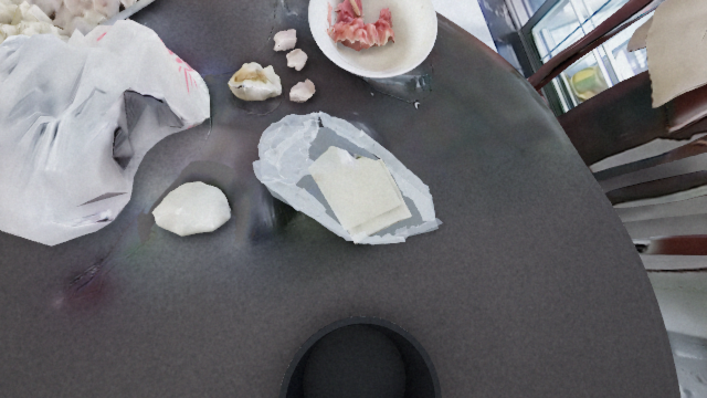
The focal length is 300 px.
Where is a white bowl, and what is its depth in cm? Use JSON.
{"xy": [409, 17], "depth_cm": 44.9}
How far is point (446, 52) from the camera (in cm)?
48.1
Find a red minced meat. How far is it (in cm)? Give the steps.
Location: (368, 35)
Endpoints: (329, 25), (392, 25)
Span in pixels = 392 − 329 = 63 px
True span ≈ 9.9 cm
Depth = focal length × true span / span in pixels = 300 × 9.9 / 63 = 47.1 cm
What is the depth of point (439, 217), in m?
0.430
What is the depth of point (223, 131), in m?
0.419
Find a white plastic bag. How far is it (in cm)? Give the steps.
Location: (101, 118)
Endpoints: (104, 25), (104, 226)
Span in pixels = 226 − 25 = 201 px
True span ≈ 23.5 cm
Depth = focal length × true span / span in pixels = 300 × 23.5 / 201 = 35.1 cm
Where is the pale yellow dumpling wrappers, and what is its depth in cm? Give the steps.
Location: (340, 174)
Endpoints: (331, 146), (374, 217)
Span in pixels = √((374 − 331)² + (217 − 146)²) = 83 px
True span ≈ 11.1 cm
Depth = focal length × true span / span in pixels = 300 × 11.1 / 83 = 40.1 cm
